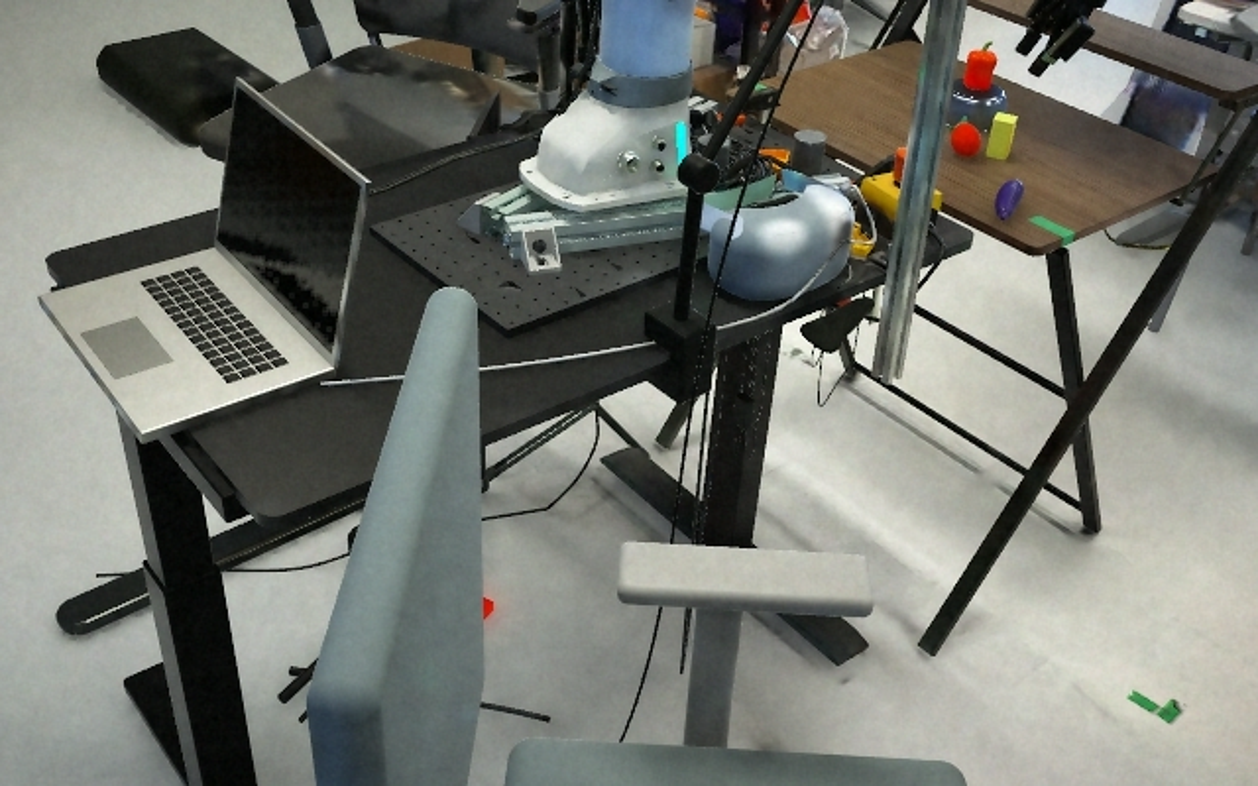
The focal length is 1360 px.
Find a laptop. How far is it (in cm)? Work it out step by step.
Location: (238, 342)
Edges: (118, 412), (345, 161)
Size in pixels = sqrt((345 - 118)**2 + (412 - 161)**2) = 338 px
Physical size ~ 33.7 cm
Depth = focal length * physical size / size in pixels = 1360 * 33.7 / 338 = 135.6 cm
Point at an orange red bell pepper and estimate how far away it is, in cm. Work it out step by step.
Location: (985, 61)
Edges: (976, 90), (985, 43)
Size in pixels = sqrt((985 - 976)**2 + (90 - 43)**2) = 48 px
Physical size ~ 7.1 cm
Depth = focal length * physical size / size in pixels = 1360 * 7.1 / 48 = 201.2 cm
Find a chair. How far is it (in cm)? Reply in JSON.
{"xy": [419, 594], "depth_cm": 83.5}
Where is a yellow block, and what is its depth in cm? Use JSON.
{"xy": [1001, 120], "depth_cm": 198.5}
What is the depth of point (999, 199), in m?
1.856
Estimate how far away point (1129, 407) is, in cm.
275.2
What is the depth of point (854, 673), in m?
2.106
